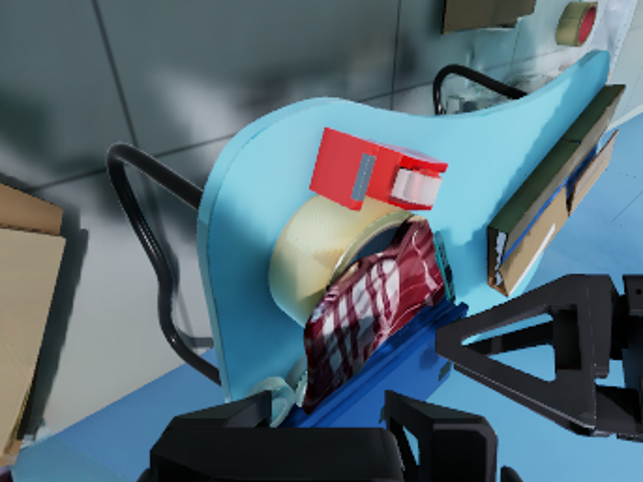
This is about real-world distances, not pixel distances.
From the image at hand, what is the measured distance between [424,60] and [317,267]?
1.895 feet

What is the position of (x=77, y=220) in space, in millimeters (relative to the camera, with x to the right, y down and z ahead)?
(-245, -21, 399)

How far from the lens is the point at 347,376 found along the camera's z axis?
0.771ft

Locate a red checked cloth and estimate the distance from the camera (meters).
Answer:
[357,325], 0.220 meters

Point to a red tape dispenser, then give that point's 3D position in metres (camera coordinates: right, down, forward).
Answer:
[396, 182], at (0.045, -0.035, 0.236)

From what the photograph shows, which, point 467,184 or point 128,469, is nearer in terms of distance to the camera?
point 467,184

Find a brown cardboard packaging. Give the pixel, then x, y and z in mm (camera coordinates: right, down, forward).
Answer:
[535,197], at (245, -49, 448)

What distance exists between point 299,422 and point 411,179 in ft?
0.672

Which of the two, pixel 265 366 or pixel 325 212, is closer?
pixel 325 212

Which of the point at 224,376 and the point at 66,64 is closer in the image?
the point at 224,376

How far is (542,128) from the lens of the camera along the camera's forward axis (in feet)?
1.462

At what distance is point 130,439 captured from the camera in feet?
1.572

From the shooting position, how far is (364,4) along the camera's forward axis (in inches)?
20.70

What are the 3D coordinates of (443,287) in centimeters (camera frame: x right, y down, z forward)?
(8.4, 3.2, 27.2)

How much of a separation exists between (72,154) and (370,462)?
0.389 m

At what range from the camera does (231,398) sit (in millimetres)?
267

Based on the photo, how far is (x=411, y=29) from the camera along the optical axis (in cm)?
60.5

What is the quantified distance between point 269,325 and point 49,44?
297mm

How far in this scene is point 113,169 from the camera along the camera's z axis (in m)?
0.385

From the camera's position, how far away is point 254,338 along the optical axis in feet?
0.841
